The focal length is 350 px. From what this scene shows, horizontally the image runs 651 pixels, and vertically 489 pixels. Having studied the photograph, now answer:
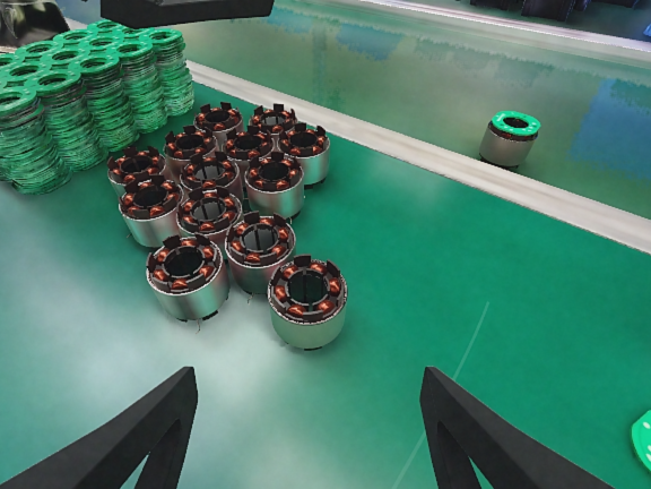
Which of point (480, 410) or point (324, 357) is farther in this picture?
point (324, 357)

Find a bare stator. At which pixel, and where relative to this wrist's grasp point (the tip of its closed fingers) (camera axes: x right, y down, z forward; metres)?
[194, 284], offset (-0.068, -0.020, 0.085)

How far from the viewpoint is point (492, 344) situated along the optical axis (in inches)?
8.63

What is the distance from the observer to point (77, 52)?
0.32 m

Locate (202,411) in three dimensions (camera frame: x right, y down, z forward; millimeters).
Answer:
(-66, 89, 186)

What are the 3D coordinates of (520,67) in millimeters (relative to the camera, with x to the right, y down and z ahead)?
(286, -261, 543)

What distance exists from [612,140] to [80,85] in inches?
21.06

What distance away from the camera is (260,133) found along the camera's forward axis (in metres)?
0.30

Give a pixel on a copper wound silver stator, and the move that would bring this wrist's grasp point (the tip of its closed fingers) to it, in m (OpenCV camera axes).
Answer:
(297,273), offset (-0.011, -0.026, 0.094)

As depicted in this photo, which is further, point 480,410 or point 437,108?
point 437,108

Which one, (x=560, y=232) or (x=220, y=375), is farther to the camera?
(x=560, y=232)

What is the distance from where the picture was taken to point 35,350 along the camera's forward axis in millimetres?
204

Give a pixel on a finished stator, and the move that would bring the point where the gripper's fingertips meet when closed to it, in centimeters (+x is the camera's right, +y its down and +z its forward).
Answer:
(513, 140), offset (18.0, -13.9, 23.2)

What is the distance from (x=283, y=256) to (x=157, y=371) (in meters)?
0.10

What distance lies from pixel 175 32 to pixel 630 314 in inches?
17.85

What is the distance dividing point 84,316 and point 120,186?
0.10 meters

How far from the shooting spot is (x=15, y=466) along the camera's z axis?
16.5cm

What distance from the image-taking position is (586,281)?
0.830 feet

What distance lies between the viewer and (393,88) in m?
0.49

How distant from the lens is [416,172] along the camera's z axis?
0.33 meters
